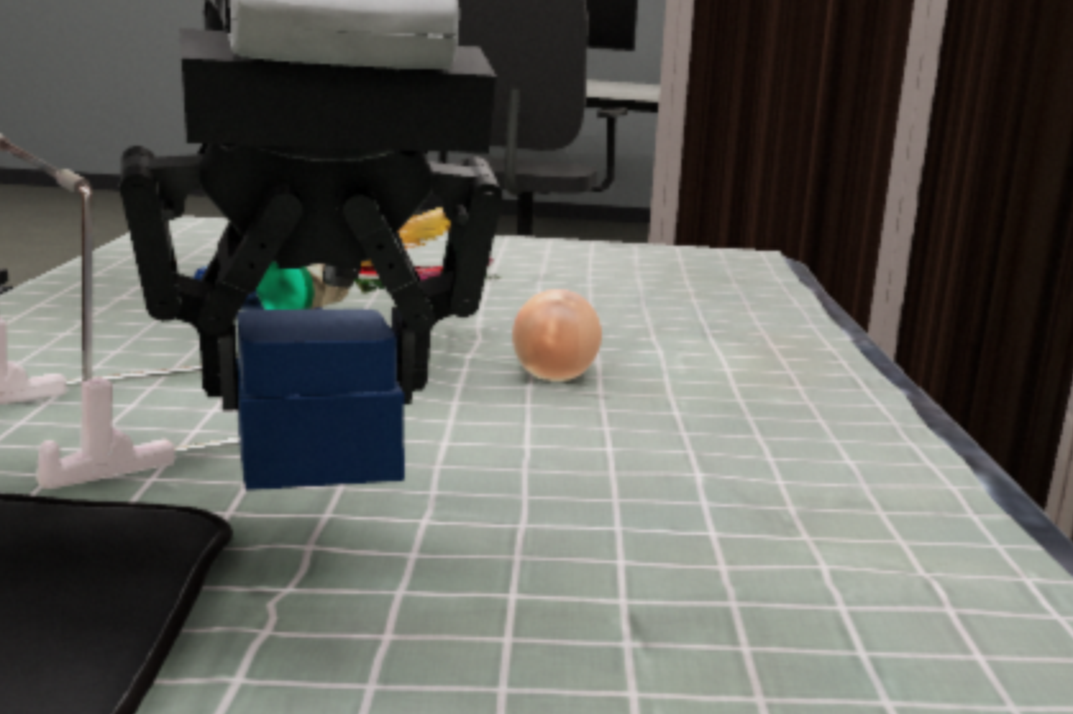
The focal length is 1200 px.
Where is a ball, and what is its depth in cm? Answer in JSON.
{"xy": [559, 331], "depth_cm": 79.9}
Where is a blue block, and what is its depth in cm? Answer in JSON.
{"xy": [288, 359], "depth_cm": 46.9}
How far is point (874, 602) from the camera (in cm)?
53.1
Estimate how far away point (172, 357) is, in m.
0.82
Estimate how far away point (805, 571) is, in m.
0.56
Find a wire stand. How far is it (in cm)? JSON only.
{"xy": [111, 451], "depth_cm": 60.2}
